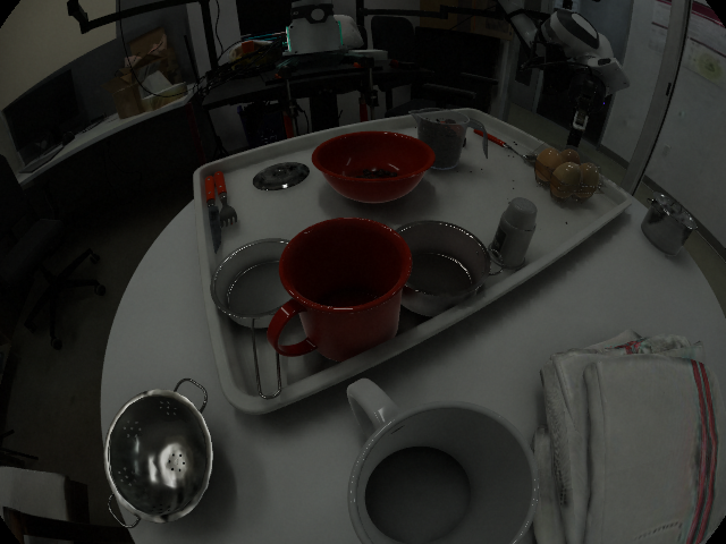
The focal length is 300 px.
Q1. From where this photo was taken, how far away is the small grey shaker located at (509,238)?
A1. roughly 0.278 m

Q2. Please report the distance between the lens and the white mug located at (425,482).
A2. roughly 0.167 m

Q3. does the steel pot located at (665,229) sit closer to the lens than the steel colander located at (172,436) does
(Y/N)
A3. N

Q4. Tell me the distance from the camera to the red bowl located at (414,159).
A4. roughly 0.412 m

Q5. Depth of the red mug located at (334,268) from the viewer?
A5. roughly 0.262 m

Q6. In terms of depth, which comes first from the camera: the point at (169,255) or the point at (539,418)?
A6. the point at (539,418)

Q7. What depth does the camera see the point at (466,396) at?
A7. roughly 0.216 m

